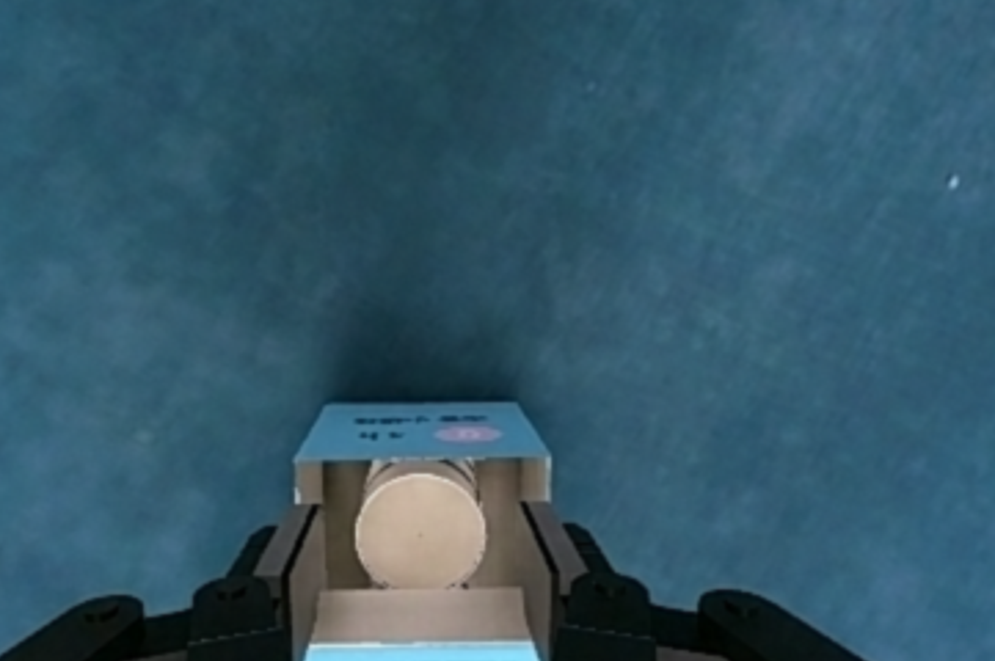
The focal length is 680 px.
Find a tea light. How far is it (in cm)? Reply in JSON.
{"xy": [425, 541], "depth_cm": 19.9}
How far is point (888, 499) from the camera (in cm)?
26.6
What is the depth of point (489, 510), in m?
0.244
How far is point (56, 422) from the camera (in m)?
0.263
